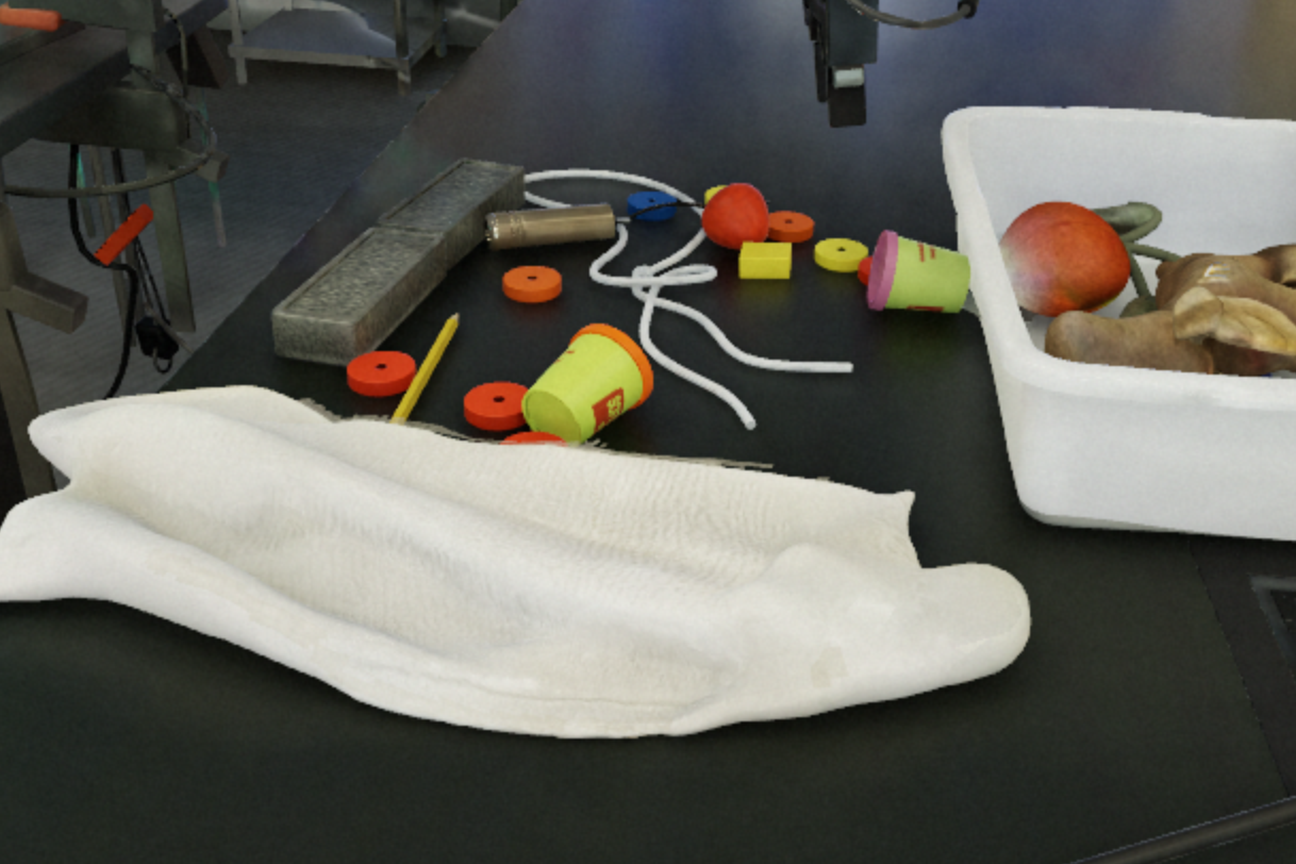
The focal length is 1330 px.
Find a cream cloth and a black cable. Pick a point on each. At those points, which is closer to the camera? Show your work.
Cream cloth: pixel (605, 560), depth ≈ 54.4 cm
Black cable: pixel (1173, 843), depth ≈ 42.6 cm
Compare the depths: 42.6 < 54.4
Answer: black cable
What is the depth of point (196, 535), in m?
0.562
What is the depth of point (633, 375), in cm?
68.1
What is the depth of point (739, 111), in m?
1.169
